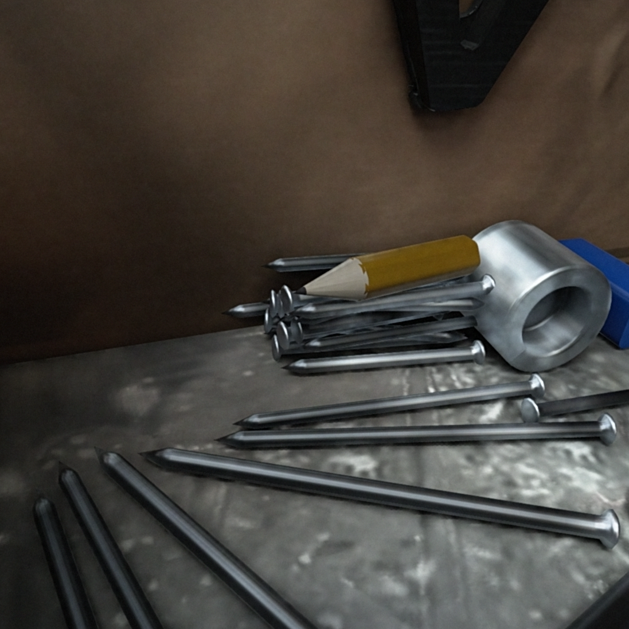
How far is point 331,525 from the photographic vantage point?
7.7cm

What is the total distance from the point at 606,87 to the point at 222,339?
9.2cm

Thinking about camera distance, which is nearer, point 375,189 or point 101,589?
point 101,589

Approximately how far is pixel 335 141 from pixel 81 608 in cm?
7.8

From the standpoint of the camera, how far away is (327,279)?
0.298 ft

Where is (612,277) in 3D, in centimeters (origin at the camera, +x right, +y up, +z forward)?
(6.0, 0.8, 11.8)

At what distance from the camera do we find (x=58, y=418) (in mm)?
91

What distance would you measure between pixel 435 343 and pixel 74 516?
0.226 feet

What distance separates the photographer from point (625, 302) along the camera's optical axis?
0.11 m

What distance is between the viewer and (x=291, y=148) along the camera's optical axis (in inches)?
3.93

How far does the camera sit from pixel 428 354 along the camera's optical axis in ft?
0.35

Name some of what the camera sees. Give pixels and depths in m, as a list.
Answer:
- long nails [359,323]: 0.101 m
- short yellow pencil [343,279]: 0.091 m

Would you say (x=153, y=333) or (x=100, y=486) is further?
(x=153, y=333)

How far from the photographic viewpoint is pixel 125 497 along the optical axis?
7.9cm

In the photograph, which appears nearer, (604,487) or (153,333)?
(604,487)

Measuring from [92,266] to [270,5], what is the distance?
0.162 feet

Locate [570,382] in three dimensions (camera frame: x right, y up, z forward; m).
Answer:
(0.047, -0.012, 0.108)

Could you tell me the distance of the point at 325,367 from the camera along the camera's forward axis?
4.05 inches
